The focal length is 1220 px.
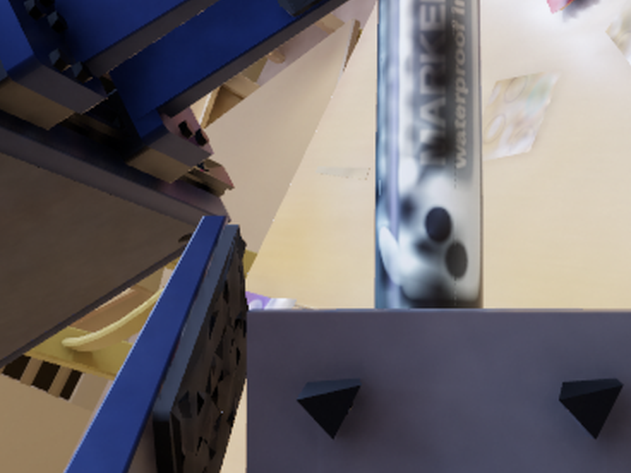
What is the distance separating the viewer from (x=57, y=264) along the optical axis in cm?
30.0

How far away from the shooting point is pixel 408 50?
0.229 meters

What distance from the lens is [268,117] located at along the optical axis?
1790 millimetres

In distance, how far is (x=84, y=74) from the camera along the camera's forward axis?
9.24 inches

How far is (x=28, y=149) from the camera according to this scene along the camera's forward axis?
242 mm

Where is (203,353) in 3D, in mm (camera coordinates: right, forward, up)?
(-14, 160, -15)

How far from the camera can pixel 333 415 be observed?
2.98 inches

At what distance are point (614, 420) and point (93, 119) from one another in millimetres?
199

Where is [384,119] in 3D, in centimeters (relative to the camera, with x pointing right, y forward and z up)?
(1.3, 23.1, 2.2)

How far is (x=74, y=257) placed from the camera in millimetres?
301

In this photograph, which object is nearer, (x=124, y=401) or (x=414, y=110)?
(x=124, y=401)

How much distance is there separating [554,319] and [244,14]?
201 millimetres

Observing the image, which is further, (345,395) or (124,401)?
(124,401)

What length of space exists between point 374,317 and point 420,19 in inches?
6.29

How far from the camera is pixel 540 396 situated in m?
0.076

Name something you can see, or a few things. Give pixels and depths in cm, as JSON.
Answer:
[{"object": "black marker pen", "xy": [424, 26], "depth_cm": 22.9}]

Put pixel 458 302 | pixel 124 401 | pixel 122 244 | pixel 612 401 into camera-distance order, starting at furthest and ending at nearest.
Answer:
pixel 122 244 → pixel 458 302 → pixel 124 401 → pixel 612 401
